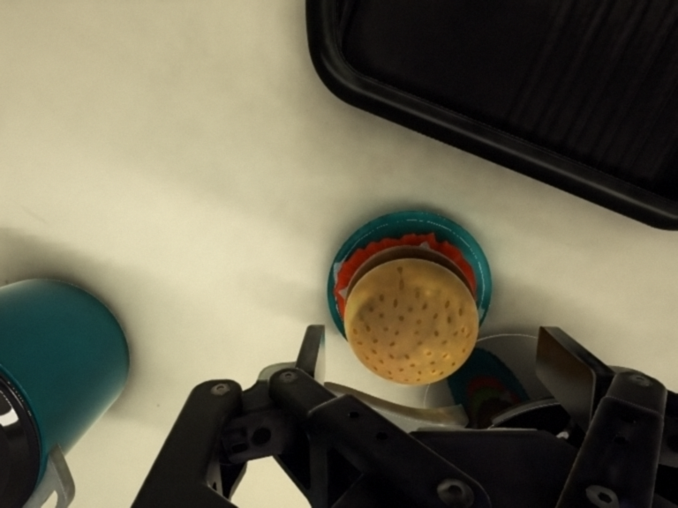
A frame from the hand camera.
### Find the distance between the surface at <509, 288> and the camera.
approximately 241 millimetres

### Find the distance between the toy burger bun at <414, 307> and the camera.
approximately 172 millimetres

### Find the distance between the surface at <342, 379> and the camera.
approximately 261 millimetres

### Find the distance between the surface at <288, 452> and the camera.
approximately 111 millimetres

